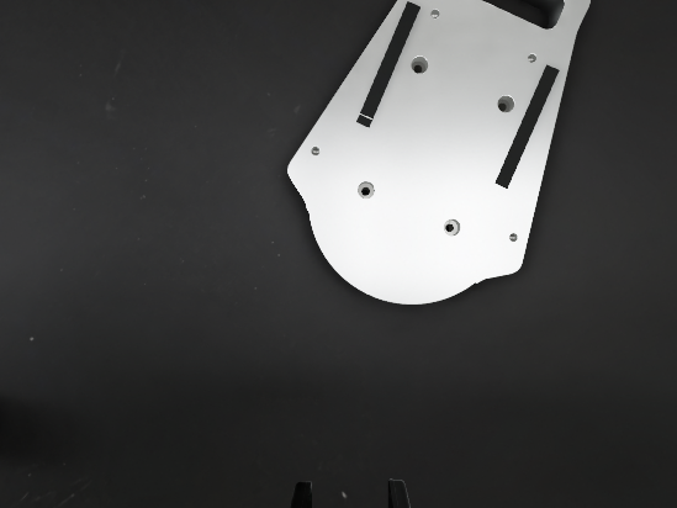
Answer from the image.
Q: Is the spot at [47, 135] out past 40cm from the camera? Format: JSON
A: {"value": false}
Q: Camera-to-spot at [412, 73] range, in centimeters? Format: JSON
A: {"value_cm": 25.6}
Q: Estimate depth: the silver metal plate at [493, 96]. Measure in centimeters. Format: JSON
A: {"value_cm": 25.5}
